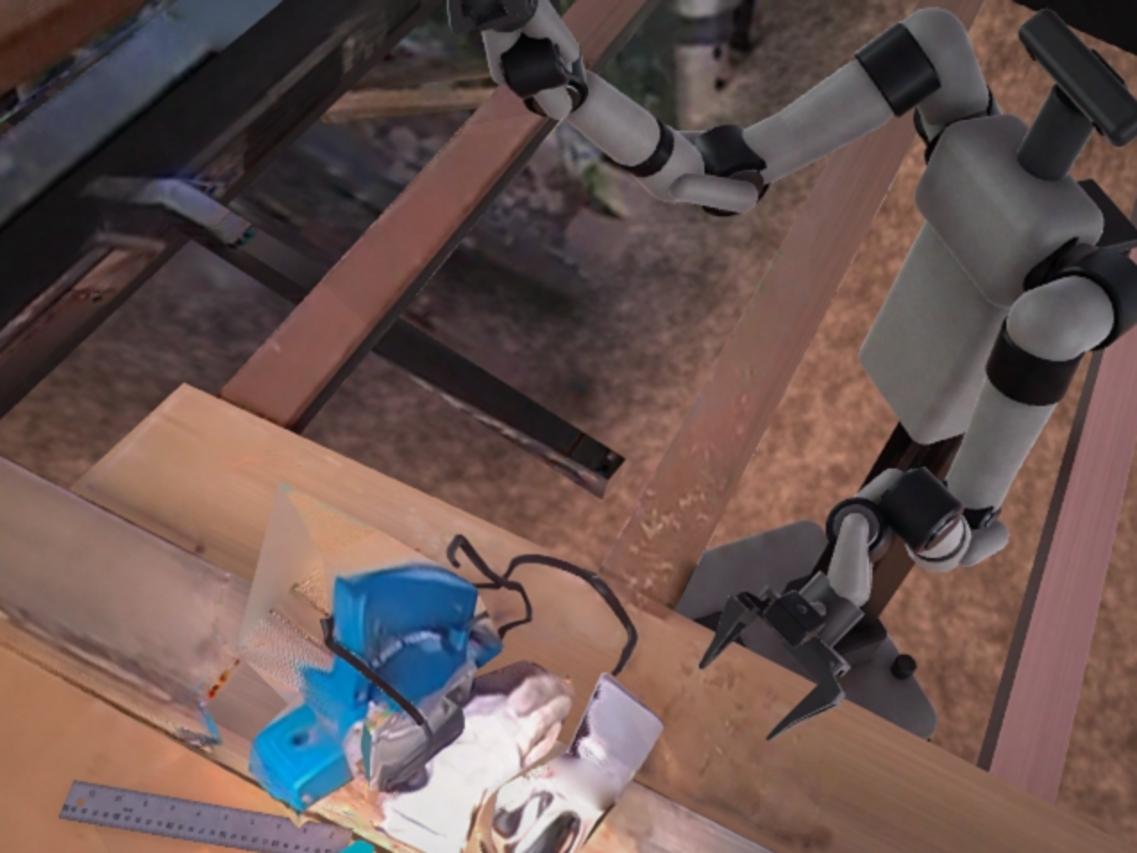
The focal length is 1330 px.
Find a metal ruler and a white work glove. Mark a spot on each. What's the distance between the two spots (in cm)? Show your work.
Metal ruler: at (274, 836), depth ≈ 127.8 cm
White work glove: at (429, 827), depth ≈ 123.5 cm
Offset across the image ≈ 15.8 cm
Depth offset = 127.8 − 123.5 = 4.3 cm
Straight-line distance = √(offset across the image² + depth offset²) = √(15.8² + 4.3²) = 16.4 cm
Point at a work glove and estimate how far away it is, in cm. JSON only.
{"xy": [530, 812], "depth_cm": 126.2}
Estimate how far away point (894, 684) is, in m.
2.359
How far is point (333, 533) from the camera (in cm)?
133.1
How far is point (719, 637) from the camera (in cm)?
125.1
